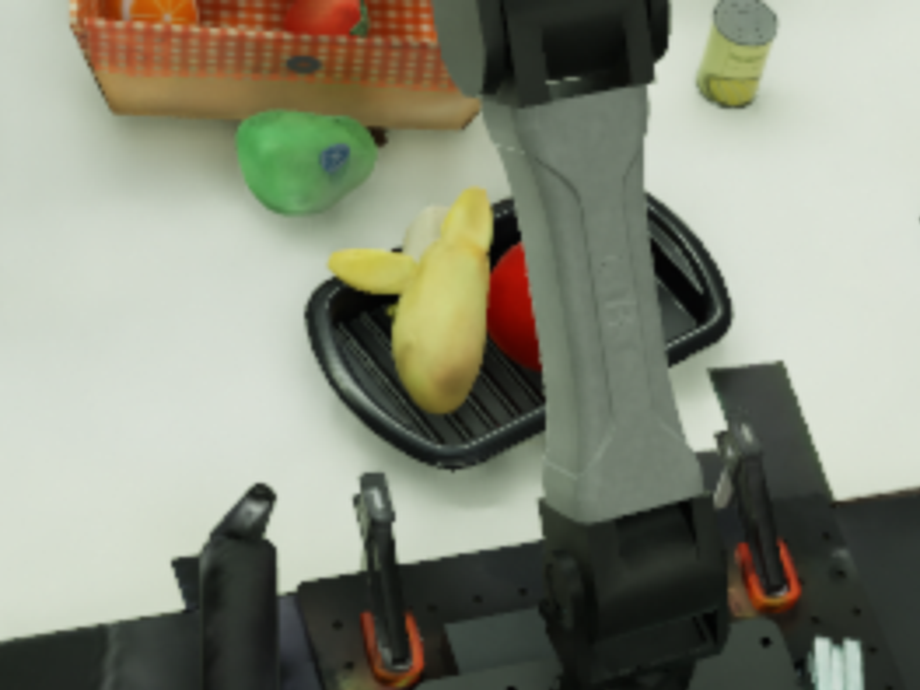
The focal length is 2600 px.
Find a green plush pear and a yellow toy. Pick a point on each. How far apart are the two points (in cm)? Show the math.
Green plush pear: pixel (313, 152), depth ≈ 155.3 cm
Yellow toy: pixel (446, 362), depth ≈ 150.0 cm
Difference in the image plane ≈ 15.7 cm
Depth difference = 155.3 − 150.0 = 5.3 cm
Total distance = √(difference in the image plane² + depth difference²) = √(15.7² + 5.3²) = 16.6 cm
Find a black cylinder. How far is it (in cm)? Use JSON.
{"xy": [246, 684], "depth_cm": 129.9}
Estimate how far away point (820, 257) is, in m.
1.67
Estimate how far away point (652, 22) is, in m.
1.16
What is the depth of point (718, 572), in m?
1.24
